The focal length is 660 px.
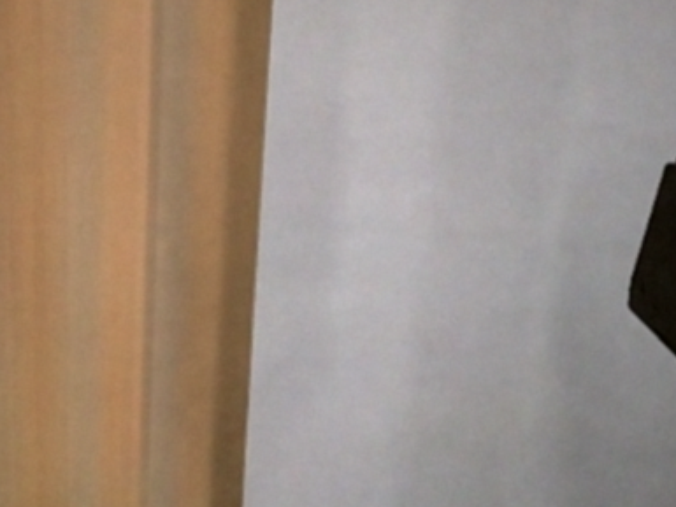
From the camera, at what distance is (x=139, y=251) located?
18.2 centimetres

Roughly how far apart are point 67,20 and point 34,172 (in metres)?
0.040

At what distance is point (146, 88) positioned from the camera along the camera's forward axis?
0.568ft

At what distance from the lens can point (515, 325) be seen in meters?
0.181

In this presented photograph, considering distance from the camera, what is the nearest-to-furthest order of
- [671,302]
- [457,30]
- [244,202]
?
[671,302] → [457,30] → [244,202]

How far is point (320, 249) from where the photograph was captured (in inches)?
6.65

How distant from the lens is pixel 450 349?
180 mm

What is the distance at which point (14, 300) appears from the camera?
0.179m

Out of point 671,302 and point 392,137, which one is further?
point 392,137

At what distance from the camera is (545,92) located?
169 millimetres

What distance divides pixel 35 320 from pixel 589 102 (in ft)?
0.524

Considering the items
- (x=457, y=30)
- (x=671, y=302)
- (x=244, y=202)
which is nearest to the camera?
(x=671, y=302)

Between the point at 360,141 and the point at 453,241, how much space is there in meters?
0.036

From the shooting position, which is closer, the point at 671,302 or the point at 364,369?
the point at 671,302

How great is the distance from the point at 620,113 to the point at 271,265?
97mm

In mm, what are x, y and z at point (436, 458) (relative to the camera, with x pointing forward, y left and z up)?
(186, -28, -59)

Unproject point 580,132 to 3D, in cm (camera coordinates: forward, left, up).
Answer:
(17.2, -6.1, 3.1)

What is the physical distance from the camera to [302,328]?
0.566ft

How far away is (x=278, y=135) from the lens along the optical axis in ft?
0.529

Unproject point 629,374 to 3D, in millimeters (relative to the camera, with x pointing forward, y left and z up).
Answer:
(190, -82, -34)

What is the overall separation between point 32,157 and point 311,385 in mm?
97

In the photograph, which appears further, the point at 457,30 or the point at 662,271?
the point at 457,30
